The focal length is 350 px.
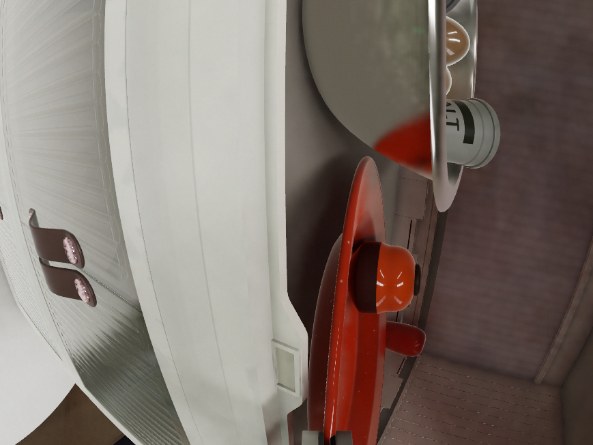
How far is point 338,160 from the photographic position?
0.21 m

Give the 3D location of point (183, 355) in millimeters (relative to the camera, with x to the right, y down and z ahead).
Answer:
(-44, 51, 122)

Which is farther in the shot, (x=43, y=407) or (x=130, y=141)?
(x=43, y=407)

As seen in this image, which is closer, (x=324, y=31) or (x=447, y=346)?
(x=324, y=31)

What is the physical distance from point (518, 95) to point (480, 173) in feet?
0.28

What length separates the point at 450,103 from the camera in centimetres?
16.1

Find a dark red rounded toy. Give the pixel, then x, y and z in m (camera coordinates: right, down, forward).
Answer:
(395, 337), at (0.111, 0.130, 0.365)

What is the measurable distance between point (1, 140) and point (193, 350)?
0.855 ft

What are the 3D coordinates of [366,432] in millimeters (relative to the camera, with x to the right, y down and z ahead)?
(56, 177, 250)

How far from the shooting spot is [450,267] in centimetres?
35.1

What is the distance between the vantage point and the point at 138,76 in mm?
86

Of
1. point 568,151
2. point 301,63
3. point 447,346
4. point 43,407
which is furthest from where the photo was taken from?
point 43,407

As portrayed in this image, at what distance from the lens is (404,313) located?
395mm

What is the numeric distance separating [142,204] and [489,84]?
0.31 metres

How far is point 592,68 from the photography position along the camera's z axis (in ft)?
0.69

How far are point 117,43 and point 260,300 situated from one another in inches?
3.56

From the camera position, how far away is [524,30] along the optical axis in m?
0.23

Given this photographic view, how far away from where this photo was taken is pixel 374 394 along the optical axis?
0.930 ft

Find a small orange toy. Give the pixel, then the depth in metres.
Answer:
(386,290), 0.220 metres
